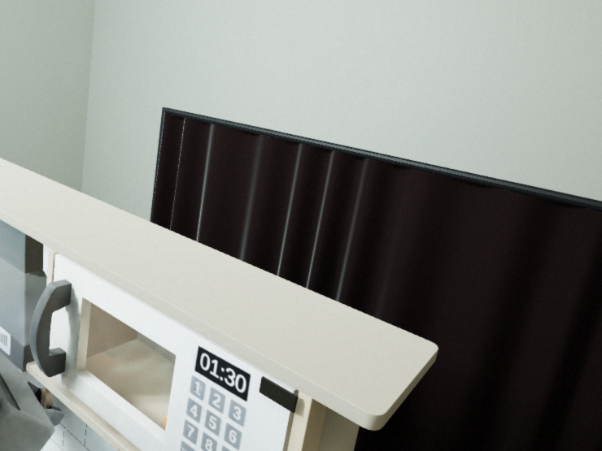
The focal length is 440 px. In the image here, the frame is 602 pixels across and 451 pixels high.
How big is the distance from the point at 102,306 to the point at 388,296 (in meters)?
0.860

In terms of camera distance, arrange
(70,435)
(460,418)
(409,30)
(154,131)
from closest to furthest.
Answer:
(70,435) → (460,418) → (409,30) → (154,131)

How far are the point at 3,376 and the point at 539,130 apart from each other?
144.7cm

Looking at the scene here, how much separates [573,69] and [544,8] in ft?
0.681

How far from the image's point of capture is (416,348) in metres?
0.332

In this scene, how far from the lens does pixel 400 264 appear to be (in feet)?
3.621

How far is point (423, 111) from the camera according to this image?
1.543m

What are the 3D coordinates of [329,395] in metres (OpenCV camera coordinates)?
(0.017, 0.099, 0.263)

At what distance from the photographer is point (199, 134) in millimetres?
1428

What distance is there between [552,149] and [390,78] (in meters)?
0.600

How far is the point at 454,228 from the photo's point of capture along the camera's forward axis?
1062 millimetres

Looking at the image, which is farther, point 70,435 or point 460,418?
point 460,418

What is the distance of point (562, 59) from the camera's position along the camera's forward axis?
129.6 centimetres

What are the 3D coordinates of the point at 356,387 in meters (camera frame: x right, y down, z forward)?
(0.034, 0.097, 0.271)

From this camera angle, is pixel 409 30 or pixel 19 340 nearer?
pixel 19 340

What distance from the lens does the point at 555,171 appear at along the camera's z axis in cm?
134.5

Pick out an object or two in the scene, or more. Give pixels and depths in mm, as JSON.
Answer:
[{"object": "microwave door", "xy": [215, 418], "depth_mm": 317}]

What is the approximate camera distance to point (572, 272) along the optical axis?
91.0 centimetres
